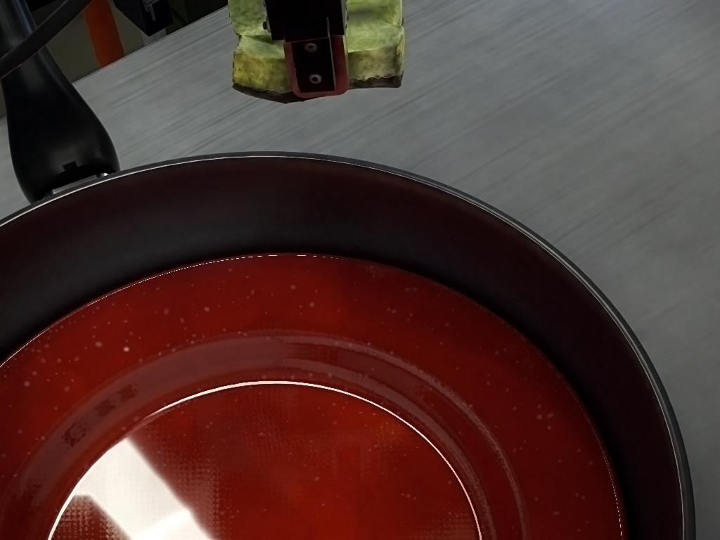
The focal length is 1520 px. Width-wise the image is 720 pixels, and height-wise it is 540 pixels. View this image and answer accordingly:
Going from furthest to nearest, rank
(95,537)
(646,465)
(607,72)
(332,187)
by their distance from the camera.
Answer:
(607,72) > (332,187) > (95,537) > (646,465)

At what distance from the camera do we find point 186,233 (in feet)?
2.012

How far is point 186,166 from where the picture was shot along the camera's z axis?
1.965ft

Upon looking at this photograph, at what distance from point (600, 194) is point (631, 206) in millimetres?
15

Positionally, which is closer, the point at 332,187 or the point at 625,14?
the point at 332,187

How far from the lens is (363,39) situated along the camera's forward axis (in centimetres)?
54.7

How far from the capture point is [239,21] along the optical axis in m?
0.565

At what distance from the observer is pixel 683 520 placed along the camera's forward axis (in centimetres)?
48.2

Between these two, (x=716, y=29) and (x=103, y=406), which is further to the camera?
(x=716, y=29)

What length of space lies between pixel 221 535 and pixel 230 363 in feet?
0.246

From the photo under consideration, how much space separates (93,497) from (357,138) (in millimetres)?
211

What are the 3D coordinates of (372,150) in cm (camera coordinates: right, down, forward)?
(0.5, -5.3, 67.8)

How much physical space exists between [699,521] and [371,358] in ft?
0.445

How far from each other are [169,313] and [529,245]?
0.473 ft

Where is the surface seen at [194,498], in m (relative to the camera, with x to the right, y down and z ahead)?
(-0.061, 0.084, 0.558)

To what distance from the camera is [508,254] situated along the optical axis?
1.881ft

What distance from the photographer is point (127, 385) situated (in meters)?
0.584

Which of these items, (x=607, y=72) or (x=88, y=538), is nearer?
(x=88, y=538)

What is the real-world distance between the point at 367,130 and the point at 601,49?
0.390 ft

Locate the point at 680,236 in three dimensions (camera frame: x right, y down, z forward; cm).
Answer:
(13.4, -1.4, 63.4)

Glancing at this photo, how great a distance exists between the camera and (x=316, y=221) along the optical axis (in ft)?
1.998

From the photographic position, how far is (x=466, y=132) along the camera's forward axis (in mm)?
682

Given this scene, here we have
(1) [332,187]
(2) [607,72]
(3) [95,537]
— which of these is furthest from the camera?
(2) [607,72]
